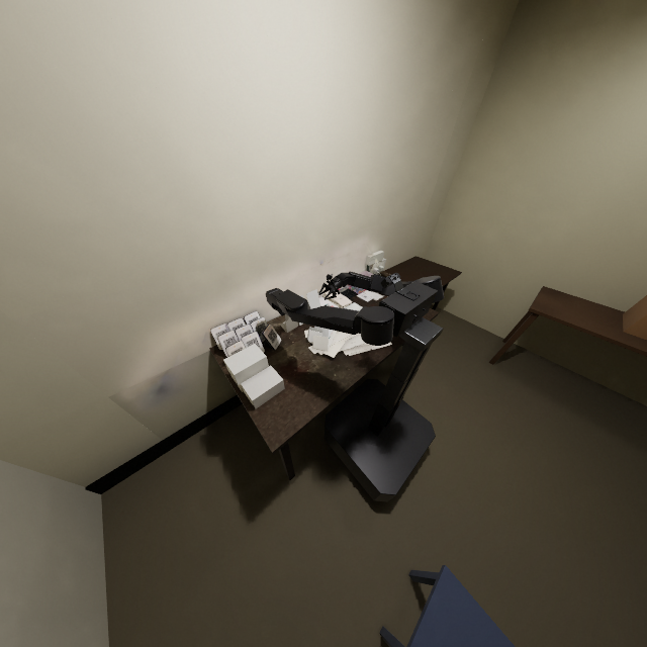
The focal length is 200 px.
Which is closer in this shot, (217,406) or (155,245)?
(155,245)

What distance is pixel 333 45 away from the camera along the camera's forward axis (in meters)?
0.933

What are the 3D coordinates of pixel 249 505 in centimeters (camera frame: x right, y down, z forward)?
(-47.2, 115.8, 128.8)

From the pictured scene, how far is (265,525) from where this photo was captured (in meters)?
1.225

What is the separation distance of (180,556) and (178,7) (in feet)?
7.678

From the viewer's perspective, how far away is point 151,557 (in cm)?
111.5

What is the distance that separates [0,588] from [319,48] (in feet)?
7.932

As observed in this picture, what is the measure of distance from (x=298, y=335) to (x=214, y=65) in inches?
48.98

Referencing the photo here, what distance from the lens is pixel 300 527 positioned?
4.014 ft

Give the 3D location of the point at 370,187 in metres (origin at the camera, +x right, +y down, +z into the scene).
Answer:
(0.354, -1.024, 1.527)

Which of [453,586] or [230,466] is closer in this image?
[453,586]

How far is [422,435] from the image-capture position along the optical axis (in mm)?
1405

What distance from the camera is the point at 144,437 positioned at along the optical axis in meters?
1.319

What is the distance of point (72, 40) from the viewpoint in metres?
0.547

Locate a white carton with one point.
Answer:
(244,360)

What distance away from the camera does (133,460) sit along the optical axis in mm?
1338

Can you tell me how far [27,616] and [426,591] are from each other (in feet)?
5.468

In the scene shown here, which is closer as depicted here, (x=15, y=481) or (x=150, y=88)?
(x=150, y=88)
